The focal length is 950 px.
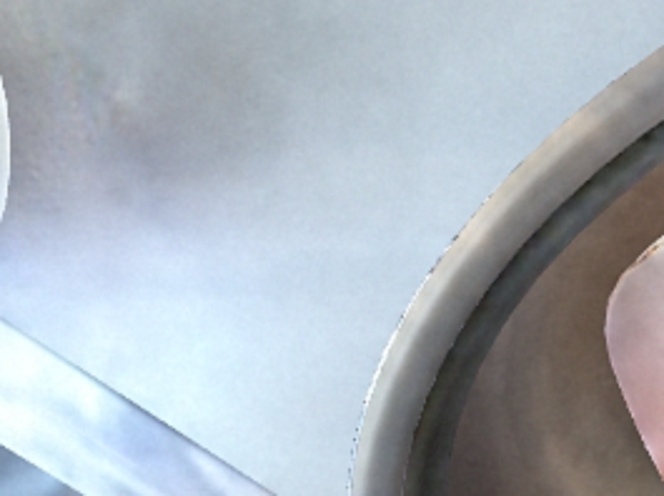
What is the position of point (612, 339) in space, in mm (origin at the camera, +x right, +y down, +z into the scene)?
(76, 25, 257)

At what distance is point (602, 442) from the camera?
29.3 cm

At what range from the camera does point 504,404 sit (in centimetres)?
26.3

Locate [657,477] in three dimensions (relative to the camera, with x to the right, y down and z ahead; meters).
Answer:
(0.103, 0.073, 0.299)

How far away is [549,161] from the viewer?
160 mm

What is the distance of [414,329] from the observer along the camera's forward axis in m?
0.18

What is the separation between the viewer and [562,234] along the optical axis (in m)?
0.18

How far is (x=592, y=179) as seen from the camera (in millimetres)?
169

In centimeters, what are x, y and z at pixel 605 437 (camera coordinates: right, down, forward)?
(8.4, 5.9, 29.3)

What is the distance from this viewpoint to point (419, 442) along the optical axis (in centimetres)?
19.8

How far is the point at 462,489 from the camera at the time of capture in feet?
0.82

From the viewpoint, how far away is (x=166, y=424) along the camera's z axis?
0.31m
